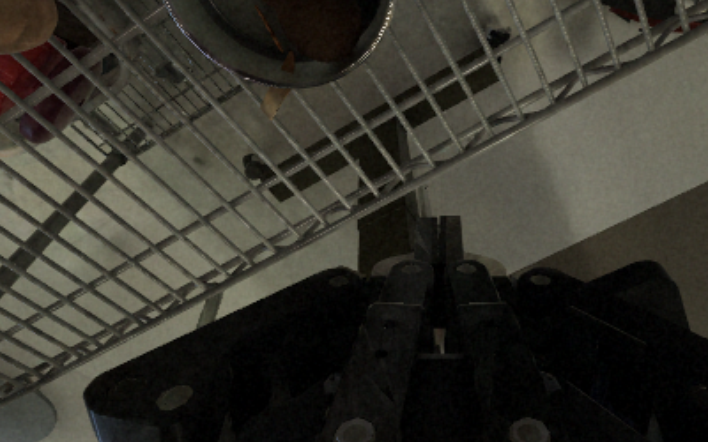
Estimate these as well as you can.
Input: Is pixel [128, 419] less than 2 inches from the camera? Answer yes or no.
Output: No
Input: How far from the camera would you say pixel [538, 336] is, in inches? No need to be exact.
Output: 4
Input: Which object lies further away from the lens, pixel [507, 391] or pixel [285, 382]?
Output: pixel [285, 382]
Input: I'd like the distance from the camera to pixel [138, 122]. (in inches) No need to be exact.
Output: 11
Input: At what distance from the camera does pixel [369, 437] appear, in inches? No need to be exact.
Output: 3
Input: How far away does pixel [101, 421] sit from the point where this was shot, in inches? No need to be exact.
Output: 3
Input: In the actual world, pixel [101, 421] is how far from pixel [538, 336], in inches? No need to be exact.
Output: 4
